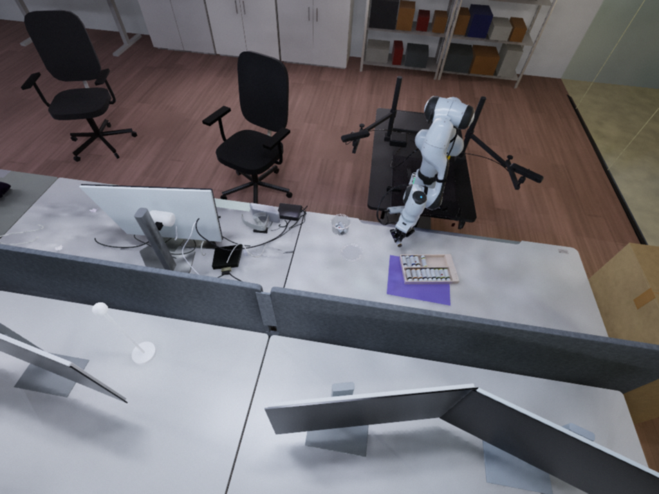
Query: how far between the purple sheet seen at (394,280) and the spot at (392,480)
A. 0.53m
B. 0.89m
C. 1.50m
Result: B
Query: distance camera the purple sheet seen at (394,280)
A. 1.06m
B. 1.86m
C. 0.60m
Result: B
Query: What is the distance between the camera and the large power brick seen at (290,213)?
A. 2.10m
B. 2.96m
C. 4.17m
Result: A
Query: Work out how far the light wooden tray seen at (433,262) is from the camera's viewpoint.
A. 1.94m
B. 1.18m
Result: A
